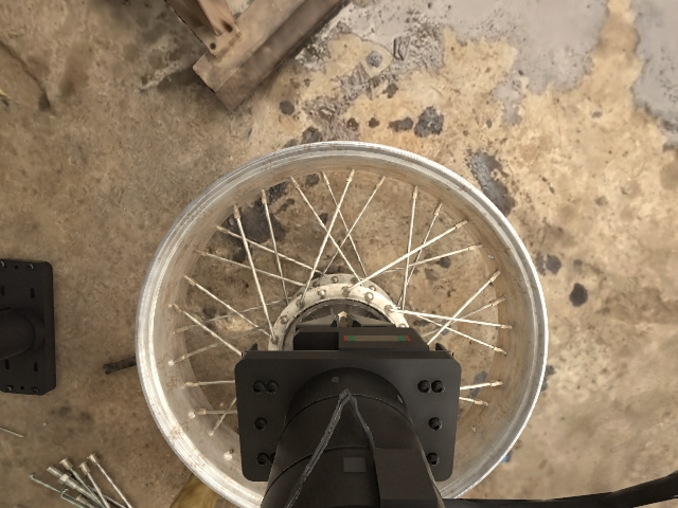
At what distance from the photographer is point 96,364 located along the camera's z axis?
0.305 m

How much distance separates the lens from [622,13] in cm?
26.0

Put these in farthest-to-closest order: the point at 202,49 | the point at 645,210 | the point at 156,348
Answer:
the point at 645,210 → the point at 202,49 → the point at 156,348

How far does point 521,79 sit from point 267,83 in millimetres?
330

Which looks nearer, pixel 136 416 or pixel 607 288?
pixel 607 288

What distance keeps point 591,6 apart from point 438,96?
226mm

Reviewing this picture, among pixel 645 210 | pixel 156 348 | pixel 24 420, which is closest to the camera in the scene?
pixel 156 348

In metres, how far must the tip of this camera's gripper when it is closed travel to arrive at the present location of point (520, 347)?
0.199

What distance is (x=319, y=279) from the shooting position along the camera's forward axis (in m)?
0.243

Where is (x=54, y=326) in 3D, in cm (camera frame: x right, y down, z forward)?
(-42.1, 10.7, 29.8)

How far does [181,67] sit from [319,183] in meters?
0.227

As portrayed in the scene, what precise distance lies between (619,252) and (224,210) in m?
0.526

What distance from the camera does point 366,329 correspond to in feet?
0.367

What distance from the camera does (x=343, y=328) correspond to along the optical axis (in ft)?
0.371

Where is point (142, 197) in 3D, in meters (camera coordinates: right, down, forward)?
(-0.268, -0.077, 0.275)

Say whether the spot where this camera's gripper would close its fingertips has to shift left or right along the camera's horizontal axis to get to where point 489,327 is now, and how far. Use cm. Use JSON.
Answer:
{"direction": "right", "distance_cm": 21.4}

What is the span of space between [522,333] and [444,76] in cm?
32.4

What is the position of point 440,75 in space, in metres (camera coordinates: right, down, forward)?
(0.131, -0.230, 0.260)

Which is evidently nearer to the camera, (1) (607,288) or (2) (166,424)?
(2) (166,424)

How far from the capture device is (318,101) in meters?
0.259

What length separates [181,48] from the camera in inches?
9.99

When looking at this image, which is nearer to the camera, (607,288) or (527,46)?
(527,46)

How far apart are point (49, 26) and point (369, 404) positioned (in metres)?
0.535

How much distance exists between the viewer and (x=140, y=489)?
12.72 inches

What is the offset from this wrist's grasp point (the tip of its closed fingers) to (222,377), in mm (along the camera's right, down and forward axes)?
(-180, 122, 113)

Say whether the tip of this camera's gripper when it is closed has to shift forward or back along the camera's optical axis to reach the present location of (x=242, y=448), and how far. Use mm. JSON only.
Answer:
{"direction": "back", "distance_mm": 97}

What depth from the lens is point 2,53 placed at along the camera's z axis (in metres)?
0.259
